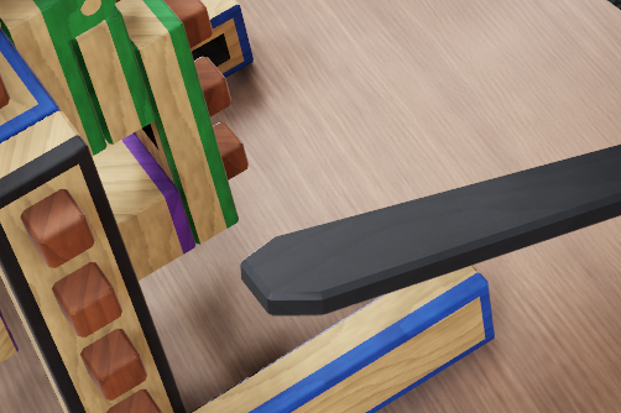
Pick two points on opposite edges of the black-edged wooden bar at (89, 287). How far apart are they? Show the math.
Real size ≈ 3.3 cm
Edges: (21, 319), (133, 267)
Apparent size = √((133 − 21)² + (319 − 267)²) = 123 px
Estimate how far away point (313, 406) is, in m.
0.556
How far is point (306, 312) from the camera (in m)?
0.313
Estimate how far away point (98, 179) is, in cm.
47.1
